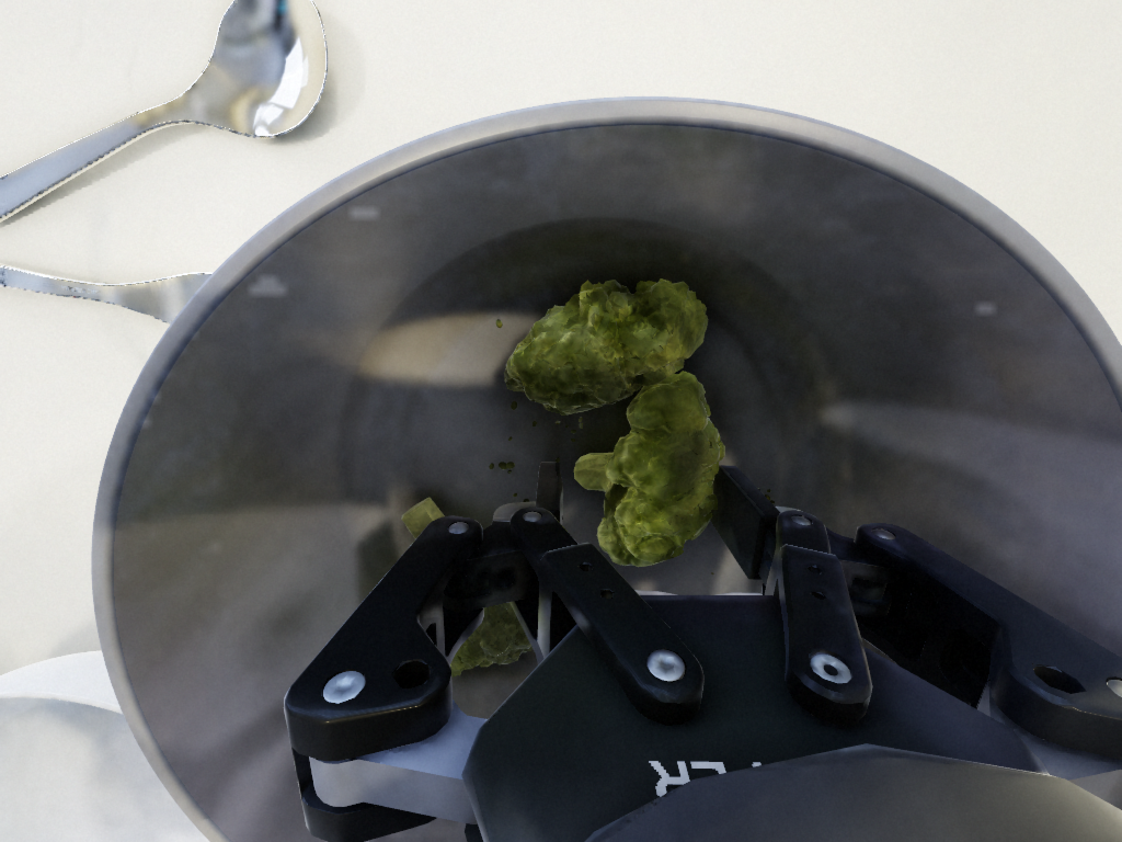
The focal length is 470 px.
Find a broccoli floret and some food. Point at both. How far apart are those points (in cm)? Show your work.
Broccoli floret: at (656, 320), depth ≈ 14.5 cm
Food: at (663, 504), depth ≈ 14.9 cm
Difference in the image plane ≈ 5.7 cm
Depth difference = 14.9 - 14.5 = 0.4 cm
Distance = √(difference in the image plane² + depth difference²) = √(5.7² + 0.4²) = 5.7 cm
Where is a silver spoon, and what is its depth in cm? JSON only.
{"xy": [288, 48], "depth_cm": 15.8}
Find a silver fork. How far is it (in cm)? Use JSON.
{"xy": [164, 300], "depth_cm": 18.7}
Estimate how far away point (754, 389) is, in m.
0.181
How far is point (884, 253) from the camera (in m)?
0.094
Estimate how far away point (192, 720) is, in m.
0.107
